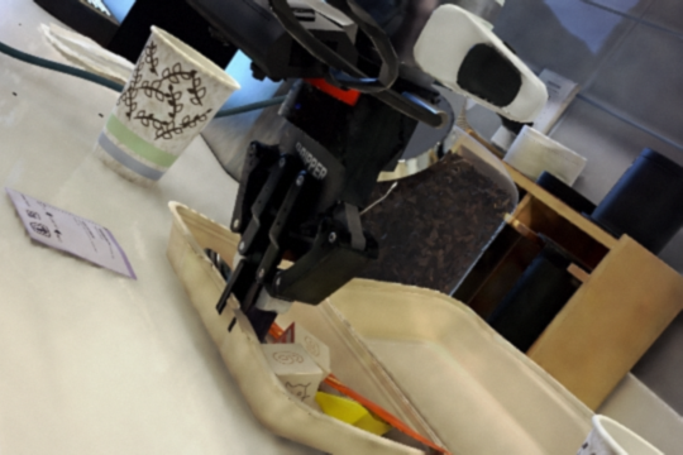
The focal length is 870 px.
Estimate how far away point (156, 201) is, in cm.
71.2
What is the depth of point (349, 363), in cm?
59.4
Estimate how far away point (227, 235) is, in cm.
64.1
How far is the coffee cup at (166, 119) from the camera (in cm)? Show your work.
Actual size ≈ 7.0 cm
Endpoints: (122, 90), (194, 138)
Size in the image = √((194 - 122)² + (138 - 90)²) = 87 px
Depth = focal length × actual size / size in the image = 870 × 7.0 / 87 = 70.0 cm
